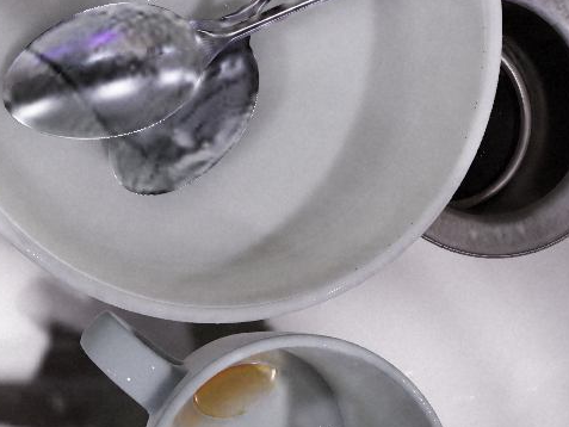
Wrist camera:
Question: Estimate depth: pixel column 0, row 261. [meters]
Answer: 0.231

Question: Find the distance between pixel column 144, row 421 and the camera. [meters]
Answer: 0.245

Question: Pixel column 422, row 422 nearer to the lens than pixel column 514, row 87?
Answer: Yes

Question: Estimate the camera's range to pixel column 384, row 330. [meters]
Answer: 0.272

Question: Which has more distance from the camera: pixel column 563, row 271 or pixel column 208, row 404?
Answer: pixel column 563, row 271

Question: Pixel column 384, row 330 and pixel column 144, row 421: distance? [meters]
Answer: 0.096

